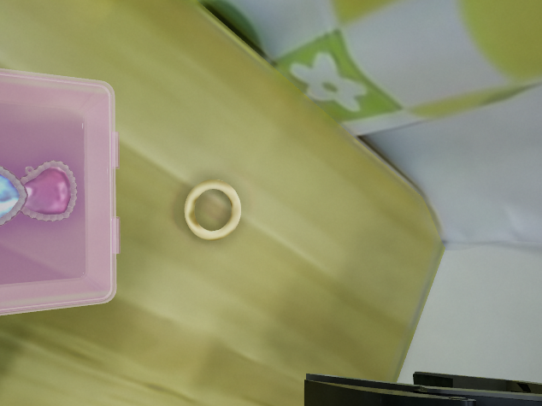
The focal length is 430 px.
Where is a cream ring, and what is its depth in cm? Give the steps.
Location: (197, 227)
Endpoints: (212, 179), (212, 240)
Size in the image = 240 - 179 = 61 px
Actual size ≈ 3.9 cm
Distance from the camera = focal length × actual size / size in the image = 430 × 3.9 / 61 = 27.5 cm
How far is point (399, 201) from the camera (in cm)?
36.5
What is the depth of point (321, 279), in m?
0.326
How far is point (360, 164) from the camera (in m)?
0.343
